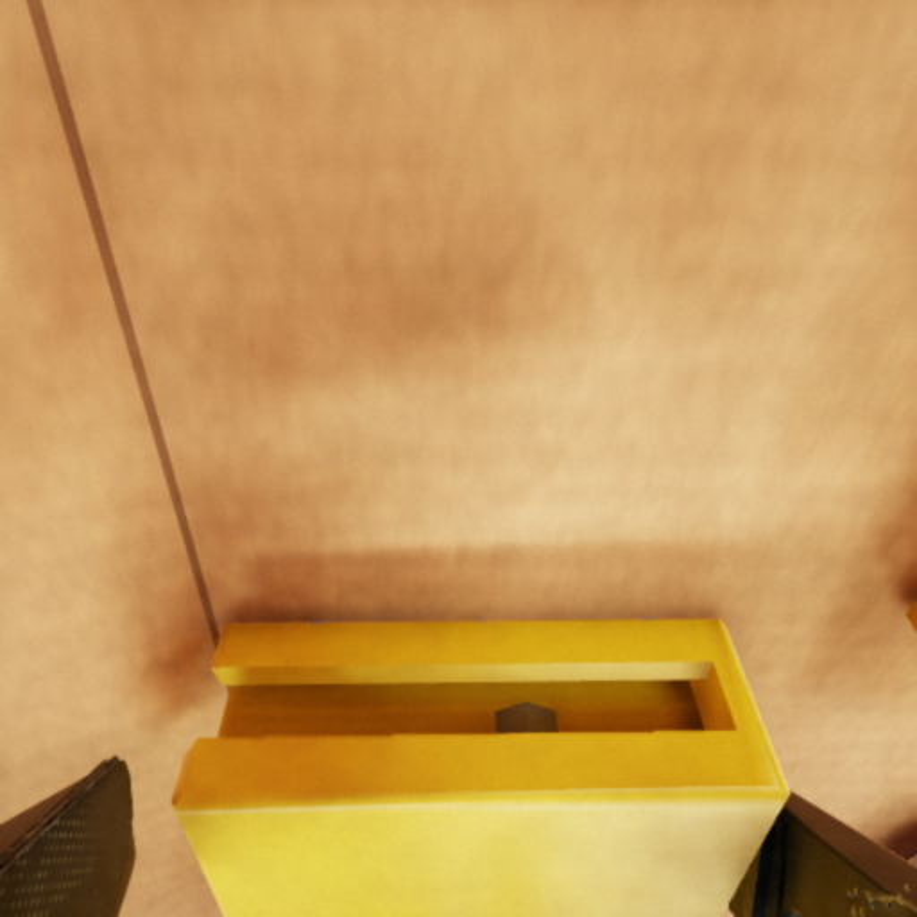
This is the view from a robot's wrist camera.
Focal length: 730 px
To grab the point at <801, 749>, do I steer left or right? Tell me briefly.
My answer: right.
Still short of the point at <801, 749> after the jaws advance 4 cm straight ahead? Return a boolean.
False
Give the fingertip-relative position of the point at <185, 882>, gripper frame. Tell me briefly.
It's 4.3 cm to the left, 3.3 cm down and 2.2 cm forward.
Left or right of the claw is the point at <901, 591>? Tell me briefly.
The answer is right.
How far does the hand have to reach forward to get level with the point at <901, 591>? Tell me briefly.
0.7 cm more.
